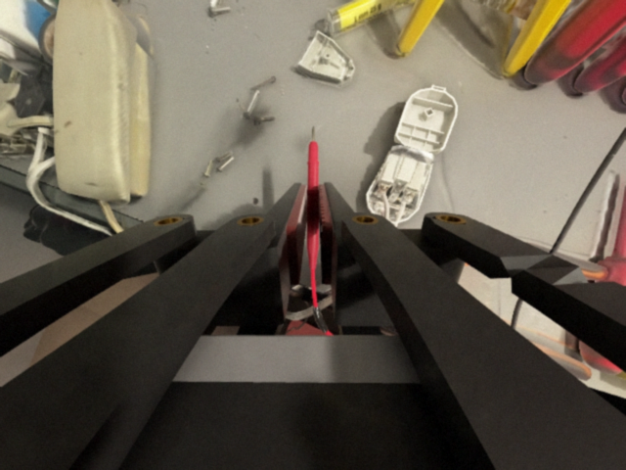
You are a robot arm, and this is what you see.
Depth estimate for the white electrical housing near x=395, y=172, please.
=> 155 mm
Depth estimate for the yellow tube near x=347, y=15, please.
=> 168 mm
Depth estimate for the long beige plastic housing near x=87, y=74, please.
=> 128 mm
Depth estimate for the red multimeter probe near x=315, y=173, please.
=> 124 mm
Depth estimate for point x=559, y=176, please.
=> 175 mm
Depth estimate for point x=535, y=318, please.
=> 172 mm
